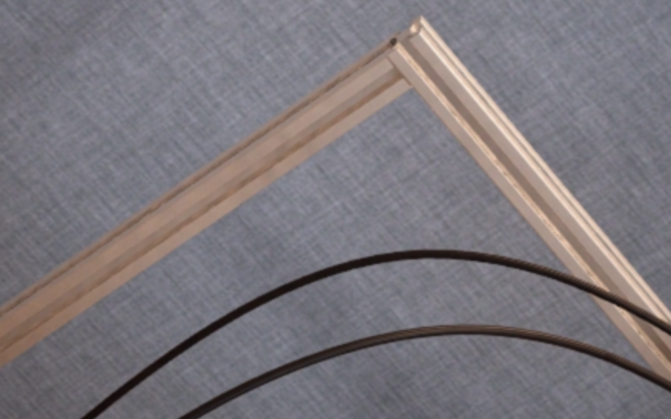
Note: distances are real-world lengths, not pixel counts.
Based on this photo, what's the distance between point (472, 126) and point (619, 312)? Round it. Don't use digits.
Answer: Twelve centimetres.
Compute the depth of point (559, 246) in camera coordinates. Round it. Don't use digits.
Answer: One hundred twenty-six centimetres.
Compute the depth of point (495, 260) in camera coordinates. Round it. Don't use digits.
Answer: One hundred fourteen centimetres.
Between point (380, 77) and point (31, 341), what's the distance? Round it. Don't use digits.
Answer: Twenty-two centimetres.
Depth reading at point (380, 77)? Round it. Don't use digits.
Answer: One hundred twenty-two centimetres.
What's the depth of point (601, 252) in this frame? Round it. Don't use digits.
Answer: One hundred twenty-six centimetres.
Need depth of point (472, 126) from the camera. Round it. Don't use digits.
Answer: One hundred twenty-three centimetres.
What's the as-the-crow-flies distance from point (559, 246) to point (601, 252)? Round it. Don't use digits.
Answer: Two centimetres.
